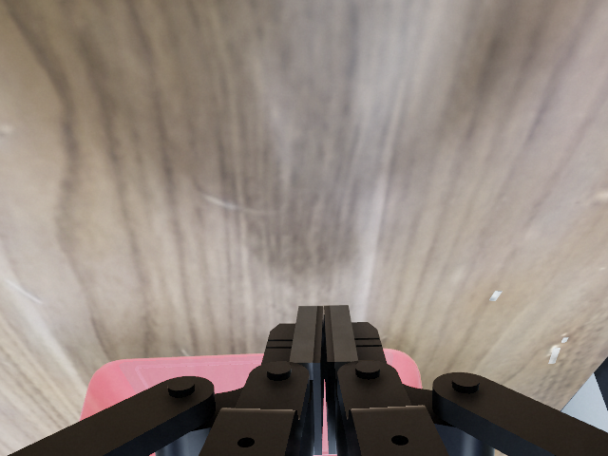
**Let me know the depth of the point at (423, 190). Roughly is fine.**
0.14m, roughly.

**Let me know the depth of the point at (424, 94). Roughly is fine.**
0.12m, roughly.

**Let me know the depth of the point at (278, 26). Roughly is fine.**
0.11m, roughly.

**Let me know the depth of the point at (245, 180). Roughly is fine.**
0.14m, roughly.

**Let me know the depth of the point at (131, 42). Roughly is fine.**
0.11m, roughly.

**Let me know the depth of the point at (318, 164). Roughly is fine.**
0.14m, roughly.

